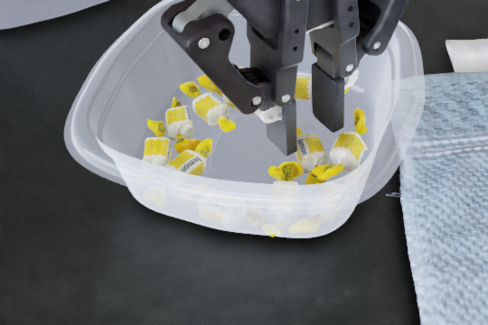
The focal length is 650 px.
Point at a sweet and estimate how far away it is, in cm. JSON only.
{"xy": [183, 126], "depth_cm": 37.5}
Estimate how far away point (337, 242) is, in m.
0.33
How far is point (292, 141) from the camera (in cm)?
34.7
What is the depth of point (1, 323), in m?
0.30
